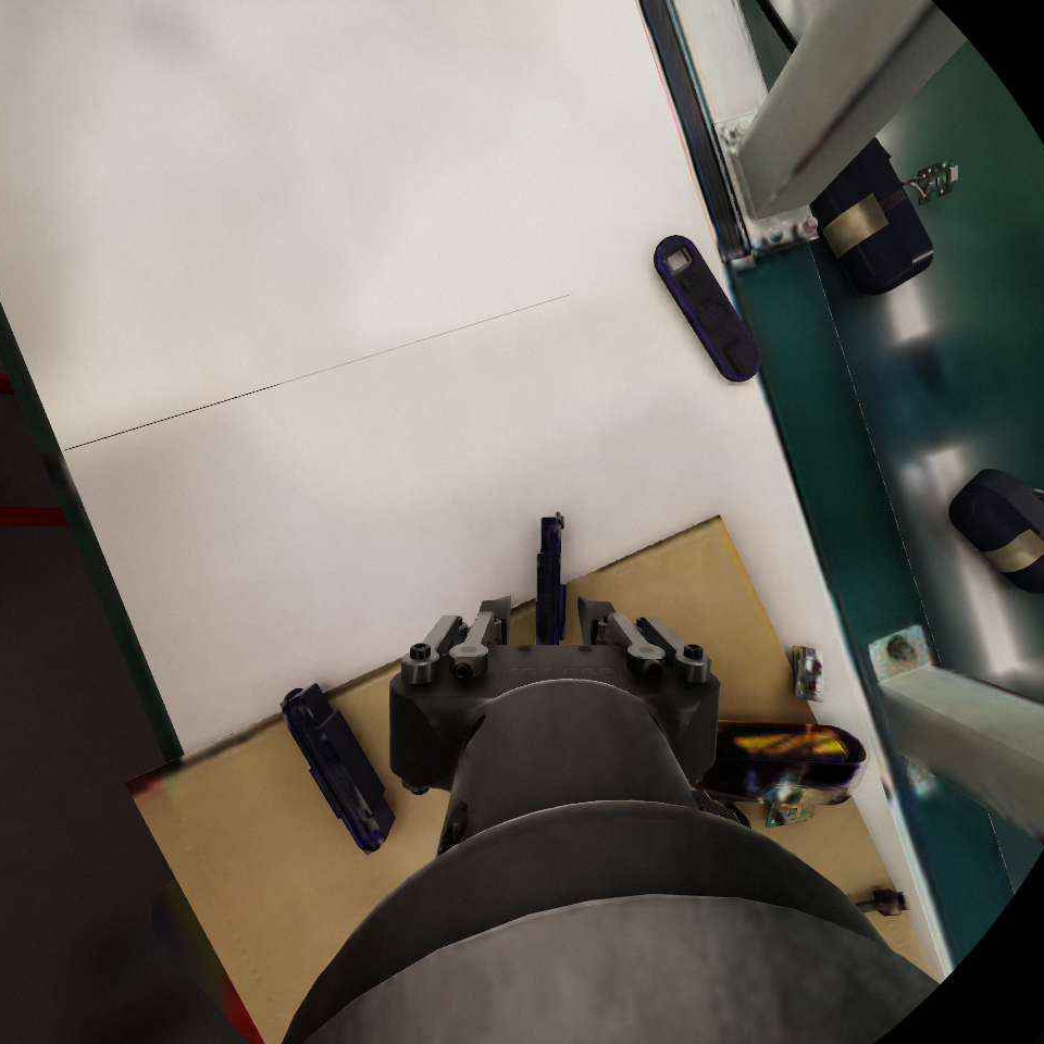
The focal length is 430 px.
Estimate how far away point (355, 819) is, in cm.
21.8
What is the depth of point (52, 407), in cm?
23.0
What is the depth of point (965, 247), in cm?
30.4
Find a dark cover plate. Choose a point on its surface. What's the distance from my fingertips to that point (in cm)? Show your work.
Where the fingertips would meet: pixel (542, 604), depth ≈ 23.7 cm
Dark cover plate: pixel (695, 294), depth ≈ 25.2 cm
Ahead = object depth − fingertip depth = 25.2 − 23.7 = 1.5 cm
Right of the fingertips ≈ 8.8 cm
Down from the fingertips ≈ -17.8 cm
Straight-line distance = √(ahead² + right² + down²) = √(1.5² + 8.8² + (-17.8)²) = 19.9 cm
